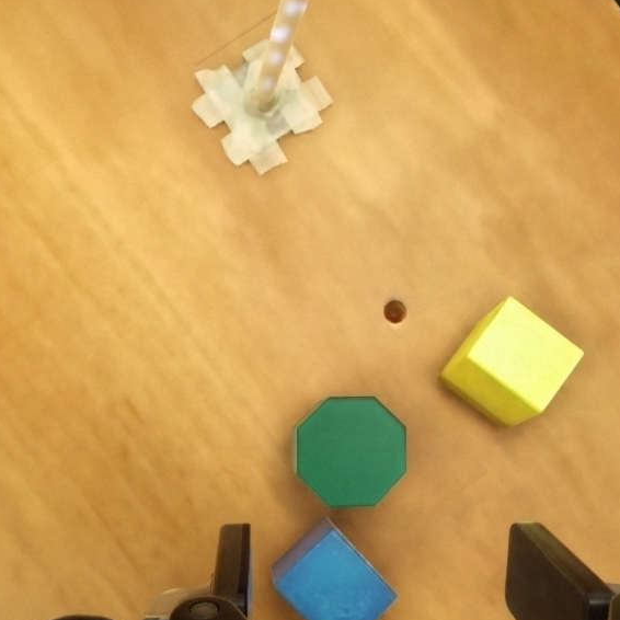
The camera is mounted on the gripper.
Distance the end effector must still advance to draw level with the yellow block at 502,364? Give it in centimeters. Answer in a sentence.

Depth-wise, along the approach, the yellow block at 502,364 lies in front of the fingers by 8.5 cm.

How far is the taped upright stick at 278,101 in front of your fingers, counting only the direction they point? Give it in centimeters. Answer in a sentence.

Projected onto the approach axis, the distance from the fingertips to the taped upright stick at 278,101 comes to 13.7 cm.

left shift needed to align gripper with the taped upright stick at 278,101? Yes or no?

yes

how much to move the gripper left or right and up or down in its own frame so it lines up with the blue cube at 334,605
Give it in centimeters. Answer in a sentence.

It's 0.3 cm left and 4.9 cm down in the gripper's frame.

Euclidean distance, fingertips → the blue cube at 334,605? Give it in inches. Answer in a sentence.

From the fingertips, the distance to the blue cube at 334,605 comes to 3.1 in.

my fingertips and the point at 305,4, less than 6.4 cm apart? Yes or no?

no

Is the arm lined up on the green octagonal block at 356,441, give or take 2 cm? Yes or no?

yes

